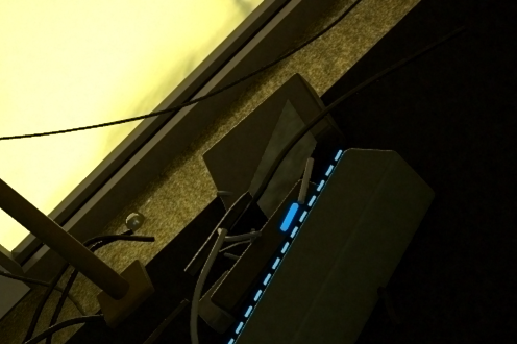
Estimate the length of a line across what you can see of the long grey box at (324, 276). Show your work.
Real span ≈ 8.8 cm
Endpoints: (284, 254), (375, 306)
Apparent span = √((375 - 284)² + (306 - 254)²) = 105 px
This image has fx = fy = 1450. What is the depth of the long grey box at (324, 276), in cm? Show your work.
Depth = focal length · real span / apparent span = 1450 · 8.8 / 105 = 121.5 cm
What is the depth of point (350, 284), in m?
1.191
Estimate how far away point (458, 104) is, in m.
1.294
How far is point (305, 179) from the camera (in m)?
1.281
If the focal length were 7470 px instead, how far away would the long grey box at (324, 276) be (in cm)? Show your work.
Depth = focal length · real span / apparent span = 7470 · 8.8 / 105 = 626.1 cm
